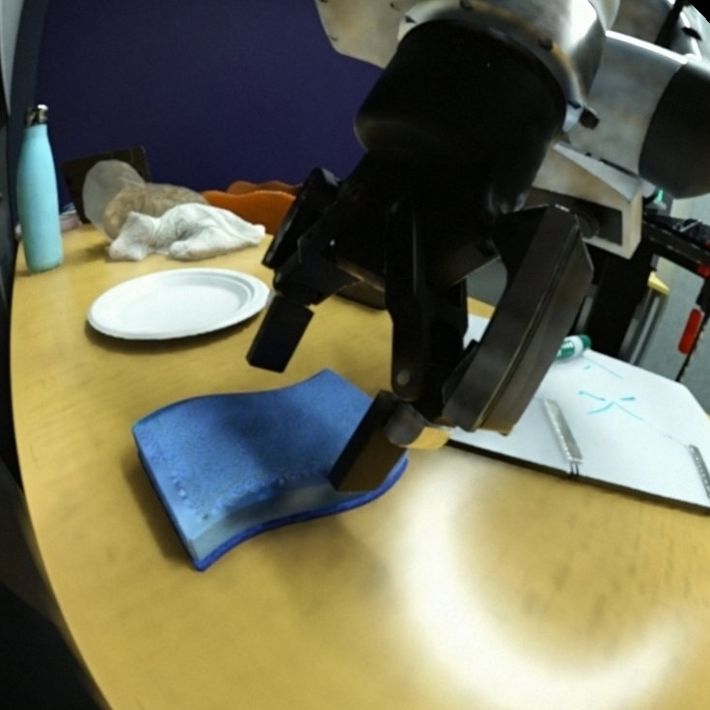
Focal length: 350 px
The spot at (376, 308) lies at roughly 339 mm from the camera.
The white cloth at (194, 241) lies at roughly 443 mm from the camera.
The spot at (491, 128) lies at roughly 89 mm from the camera.
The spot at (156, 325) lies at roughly 262 mm from the camera.
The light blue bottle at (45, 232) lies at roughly 359 mm from the camera.
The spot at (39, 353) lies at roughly 203 mm from the camera.
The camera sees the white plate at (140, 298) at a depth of 310 mm.
